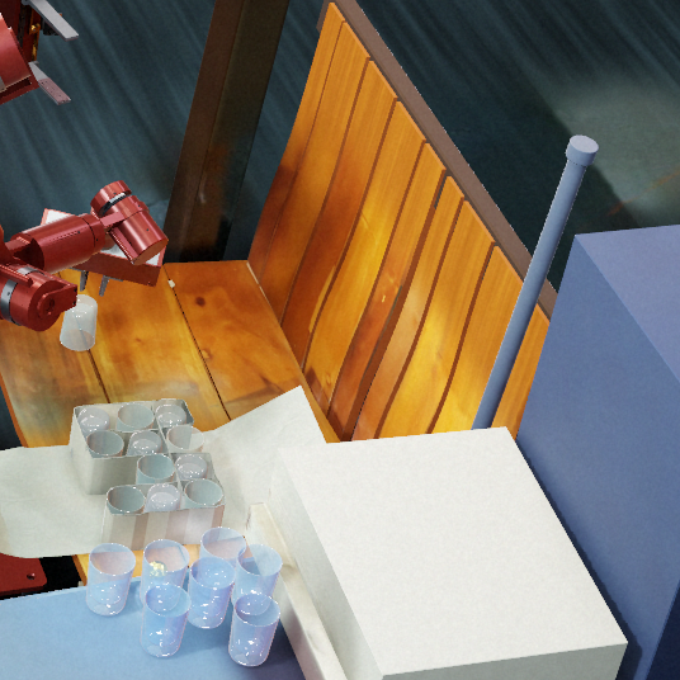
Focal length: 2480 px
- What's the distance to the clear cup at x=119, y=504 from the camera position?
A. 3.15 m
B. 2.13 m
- A.
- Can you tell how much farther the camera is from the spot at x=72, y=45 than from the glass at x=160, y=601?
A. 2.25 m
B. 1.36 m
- A.
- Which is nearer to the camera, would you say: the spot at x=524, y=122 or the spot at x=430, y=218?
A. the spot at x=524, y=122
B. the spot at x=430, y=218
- B.
